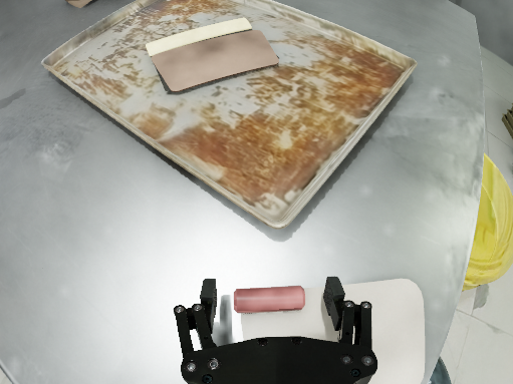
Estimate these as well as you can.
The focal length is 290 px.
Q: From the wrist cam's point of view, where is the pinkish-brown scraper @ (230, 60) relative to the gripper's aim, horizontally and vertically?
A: 3.7 centimeters left and 14.9 centimeters up in the gripper's own frame.
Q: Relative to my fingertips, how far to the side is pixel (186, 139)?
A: Something like 7.7 centimeters left.
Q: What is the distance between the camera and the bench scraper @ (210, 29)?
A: Approximately 34.0 centimeters.
